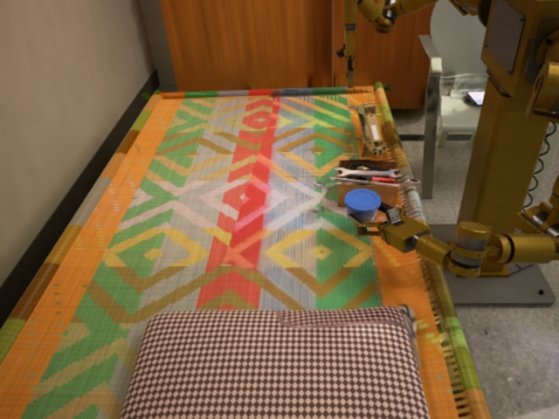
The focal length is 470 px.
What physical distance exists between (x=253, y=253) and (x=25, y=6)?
1.50 meters

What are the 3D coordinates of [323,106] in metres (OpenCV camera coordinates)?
(0.195, -0.454, 2.067)

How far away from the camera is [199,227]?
1.45 m

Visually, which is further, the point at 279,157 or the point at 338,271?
the point at 279,157

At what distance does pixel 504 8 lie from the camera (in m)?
1.30

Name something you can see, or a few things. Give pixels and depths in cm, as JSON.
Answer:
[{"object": "beige metal scissor jack", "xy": [369, 141], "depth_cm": 179.7}, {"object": "large silver open-end spanner", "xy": [383, 174], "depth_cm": 144.3}, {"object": "long silver ring spanner", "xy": [417, 182], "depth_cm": 137.0}]

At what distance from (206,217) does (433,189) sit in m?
1.26

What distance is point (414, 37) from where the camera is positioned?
2.69m

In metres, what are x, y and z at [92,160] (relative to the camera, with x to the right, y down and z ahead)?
(-0.988, -0.260, 2.462)

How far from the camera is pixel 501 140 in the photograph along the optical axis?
56.26 inches

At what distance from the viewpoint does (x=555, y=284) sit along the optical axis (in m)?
1.75

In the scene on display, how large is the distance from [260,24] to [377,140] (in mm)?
1655

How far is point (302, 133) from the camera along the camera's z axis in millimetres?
1885

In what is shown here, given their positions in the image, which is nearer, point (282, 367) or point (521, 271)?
point (282, 367)

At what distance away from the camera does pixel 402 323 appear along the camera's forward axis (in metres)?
1.03

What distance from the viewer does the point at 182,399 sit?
91.2 cm

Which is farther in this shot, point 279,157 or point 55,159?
point 55,159

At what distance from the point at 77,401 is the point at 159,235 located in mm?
547
